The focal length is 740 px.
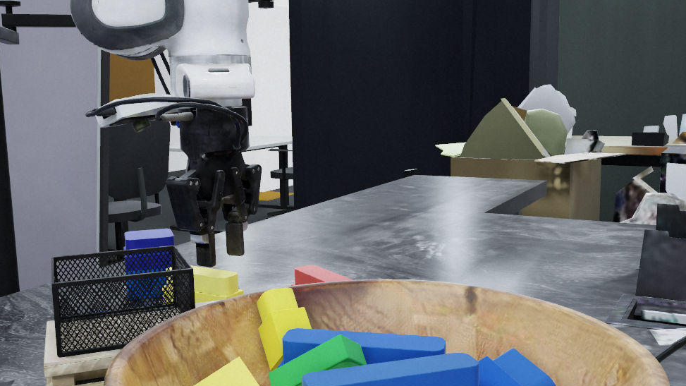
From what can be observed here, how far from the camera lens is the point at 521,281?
0.985 metres

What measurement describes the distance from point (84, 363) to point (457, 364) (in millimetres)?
291

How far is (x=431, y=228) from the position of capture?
1.345m

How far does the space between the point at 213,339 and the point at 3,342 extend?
1.098 feet

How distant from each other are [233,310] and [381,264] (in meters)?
0.503

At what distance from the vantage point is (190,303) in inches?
24.78

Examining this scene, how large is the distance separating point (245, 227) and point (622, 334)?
46.5 centimetres

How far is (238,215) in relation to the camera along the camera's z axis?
2.784ft

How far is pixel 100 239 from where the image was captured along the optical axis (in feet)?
7.845

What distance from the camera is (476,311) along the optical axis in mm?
627

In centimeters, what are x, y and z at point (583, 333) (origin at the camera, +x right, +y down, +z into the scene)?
(18.0, 10.5, 55.2)

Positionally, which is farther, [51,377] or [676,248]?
[676,248]

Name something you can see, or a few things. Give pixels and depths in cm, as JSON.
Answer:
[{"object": "black mesh tray", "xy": [182, 269], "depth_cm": 60.3}, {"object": "socket lid", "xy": [664, 254], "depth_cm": 91.5}]

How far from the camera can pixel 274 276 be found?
1.040 metres

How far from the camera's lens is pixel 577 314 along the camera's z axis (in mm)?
568

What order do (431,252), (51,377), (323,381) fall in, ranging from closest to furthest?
(323,381) → (51,377) → (431,252)

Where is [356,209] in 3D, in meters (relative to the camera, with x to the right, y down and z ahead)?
(0.028, 0.036, 1.556)

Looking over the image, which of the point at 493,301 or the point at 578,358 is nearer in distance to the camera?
the point at 578,358
